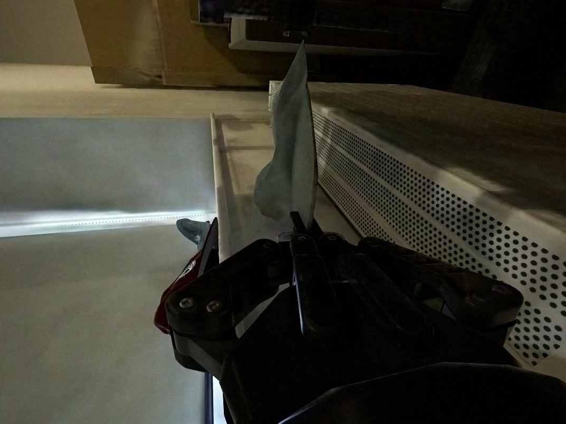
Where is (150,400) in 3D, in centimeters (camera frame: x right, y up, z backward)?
(-25.8, -36.3, -45.1)

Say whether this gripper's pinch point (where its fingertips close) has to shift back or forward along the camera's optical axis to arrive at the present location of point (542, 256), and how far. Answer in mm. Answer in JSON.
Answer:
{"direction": "back", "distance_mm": 24}

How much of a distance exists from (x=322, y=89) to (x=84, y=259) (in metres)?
0.89

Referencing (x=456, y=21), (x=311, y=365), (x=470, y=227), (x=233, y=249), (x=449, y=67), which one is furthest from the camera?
(x=449, y=67)

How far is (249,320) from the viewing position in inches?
8.39

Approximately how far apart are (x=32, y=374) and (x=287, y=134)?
0.71 metres

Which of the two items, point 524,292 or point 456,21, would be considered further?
point 456,21

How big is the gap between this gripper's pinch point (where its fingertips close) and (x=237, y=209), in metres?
0.20

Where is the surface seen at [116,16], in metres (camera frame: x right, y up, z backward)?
(-0.778, 0.907, -1.070)

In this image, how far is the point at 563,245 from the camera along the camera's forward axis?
0.460ft

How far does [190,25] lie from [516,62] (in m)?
1.27

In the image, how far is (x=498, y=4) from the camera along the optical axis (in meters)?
0.72

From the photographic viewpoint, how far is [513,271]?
0.533ft

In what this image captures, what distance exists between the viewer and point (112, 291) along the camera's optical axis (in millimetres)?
653

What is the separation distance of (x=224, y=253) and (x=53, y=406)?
1.708 ft

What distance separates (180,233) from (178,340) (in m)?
0.91

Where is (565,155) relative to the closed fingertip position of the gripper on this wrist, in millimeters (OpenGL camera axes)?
(259, 64, -90)

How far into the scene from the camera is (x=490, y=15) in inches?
29.17

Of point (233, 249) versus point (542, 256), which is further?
point (233, 249)

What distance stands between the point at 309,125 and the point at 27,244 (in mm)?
1133

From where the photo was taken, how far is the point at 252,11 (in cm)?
28.4

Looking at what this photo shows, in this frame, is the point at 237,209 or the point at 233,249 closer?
the point at 233,249

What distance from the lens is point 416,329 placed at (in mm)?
70

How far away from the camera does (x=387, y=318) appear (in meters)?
0.07

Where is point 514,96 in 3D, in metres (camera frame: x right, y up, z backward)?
(0.597, 0.303, -0.702)

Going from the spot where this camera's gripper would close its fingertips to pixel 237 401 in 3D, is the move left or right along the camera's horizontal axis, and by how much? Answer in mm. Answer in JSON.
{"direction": "left", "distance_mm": 21}

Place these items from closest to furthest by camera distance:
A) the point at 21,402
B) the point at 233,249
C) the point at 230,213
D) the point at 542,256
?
the point at 542,256, the point at 233,249, the point at 230,213, the point at 21,402
